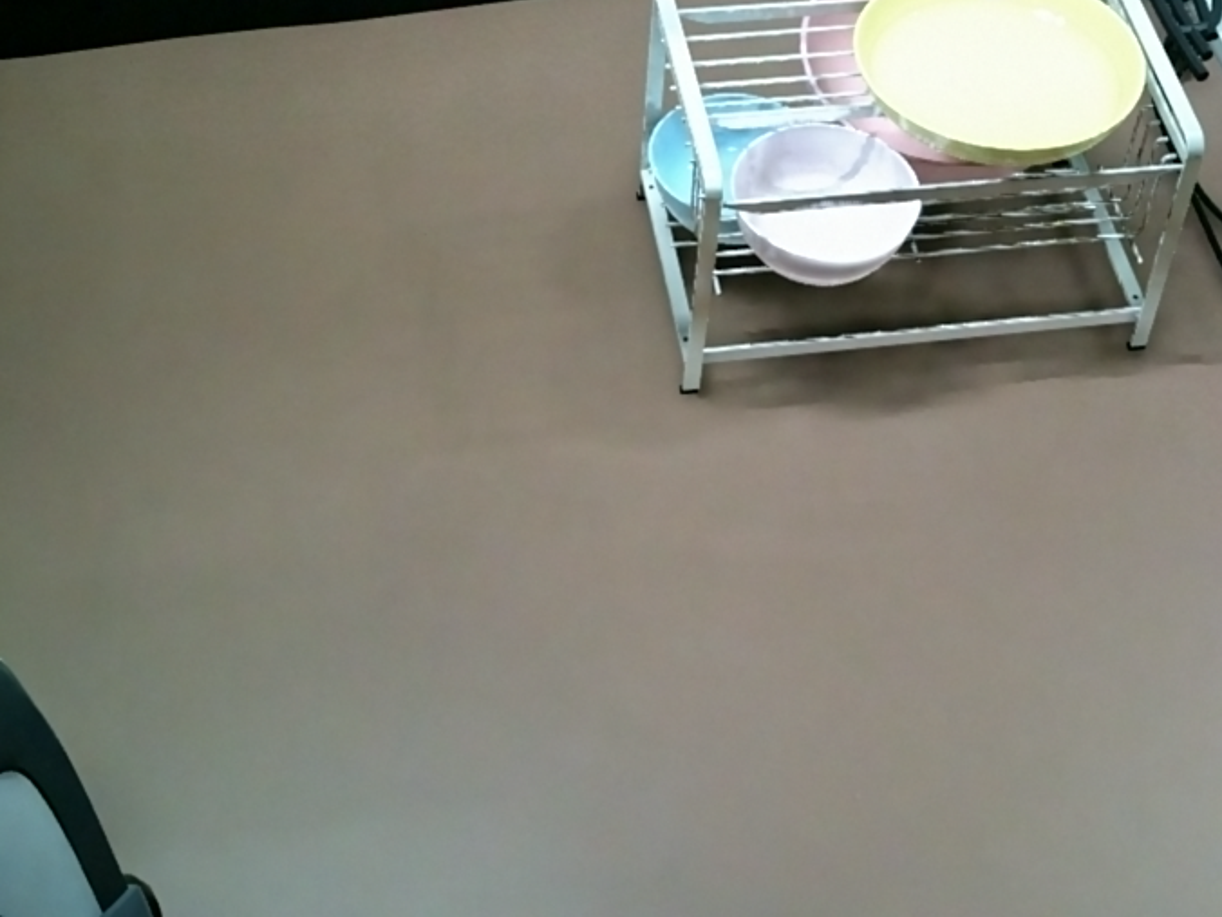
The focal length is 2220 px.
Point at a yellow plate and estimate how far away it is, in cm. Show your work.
Pixel: (1024, 100)
Edge pixels: (855, 51), (1144, 79)
Size in the image = √((1144 - 855)² + (79 - 51)²) = 290 px
Physical size ≈ 18.2 cm
Distance from the camera = focal length × physical size / size in the image = 2220 × 18.2 / 290 = 139.3 cm
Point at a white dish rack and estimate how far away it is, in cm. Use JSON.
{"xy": [686, 326], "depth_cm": 143.8}
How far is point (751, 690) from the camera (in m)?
1.284
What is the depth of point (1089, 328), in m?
1.499
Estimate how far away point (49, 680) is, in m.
1.260
